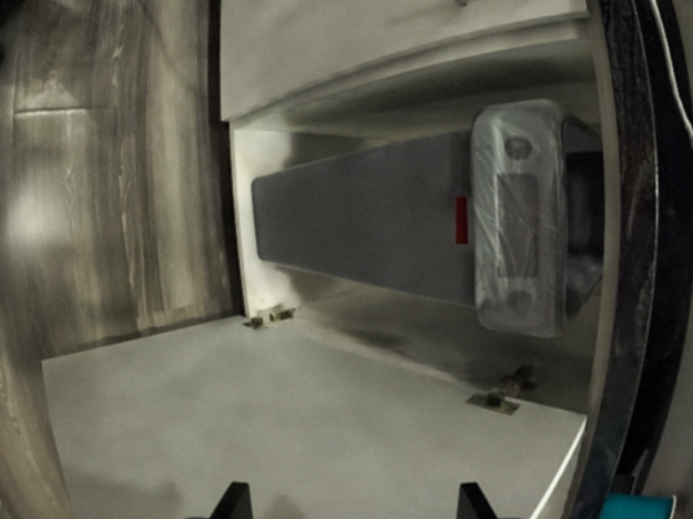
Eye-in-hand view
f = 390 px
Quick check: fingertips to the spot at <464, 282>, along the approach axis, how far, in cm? 33.5 cm
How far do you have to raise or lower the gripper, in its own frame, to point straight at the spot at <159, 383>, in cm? 5.9 cm down
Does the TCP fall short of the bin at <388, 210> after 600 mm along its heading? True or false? false
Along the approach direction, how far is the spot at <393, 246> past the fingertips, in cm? 41.0 cm
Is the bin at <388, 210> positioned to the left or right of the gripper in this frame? right
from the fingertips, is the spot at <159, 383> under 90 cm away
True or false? true
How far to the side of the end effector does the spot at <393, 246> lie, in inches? 2.1 in right
